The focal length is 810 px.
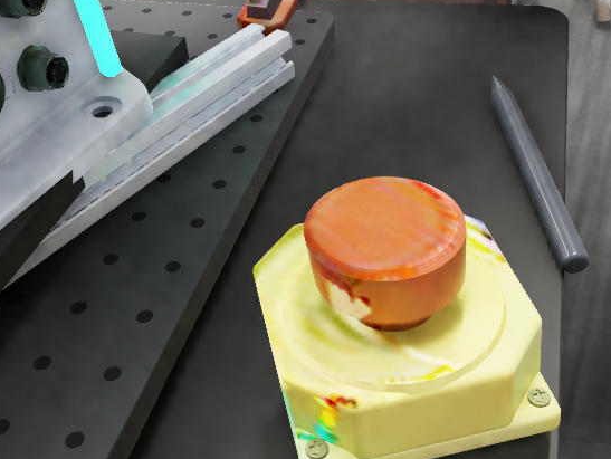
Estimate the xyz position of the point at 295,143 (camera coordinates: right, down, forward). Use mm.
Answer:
(-5, -42, 398)

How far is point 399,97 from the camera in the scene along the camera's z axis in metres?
0.42

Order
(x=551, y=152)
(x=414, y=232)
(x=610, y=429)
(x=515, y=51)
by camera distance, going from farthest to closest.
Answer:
(x=610, y=429)
(x=515, y=51)
(x=551, y=152)
(x=414, y=232)

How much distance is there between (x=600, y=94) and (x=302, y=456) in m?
1.71

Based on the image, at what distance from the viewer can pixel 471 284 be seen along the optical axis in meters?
0.21

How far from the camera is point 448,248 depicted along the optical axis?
0.618 ft

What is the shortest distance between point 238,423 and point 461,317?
0.10m

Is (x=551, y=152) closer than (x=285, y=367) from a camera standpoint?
No

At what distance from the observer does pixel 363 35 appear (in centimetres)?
47.2

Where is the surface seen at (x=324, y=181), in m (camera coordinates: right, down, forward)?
(0.009, -0.022, 0.373)

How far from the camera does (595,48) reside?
6.250 ft

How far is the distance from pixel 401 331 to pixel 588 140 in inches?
60.53

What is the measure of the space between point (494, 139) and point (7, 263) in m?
0.22

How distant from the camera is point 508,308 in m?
0.21

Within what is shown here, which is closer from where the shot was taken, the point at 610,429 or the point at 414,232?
the point at 414,232

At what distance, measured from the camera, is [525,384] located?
0.690 feet

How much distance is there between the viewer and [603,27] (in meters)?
1.98
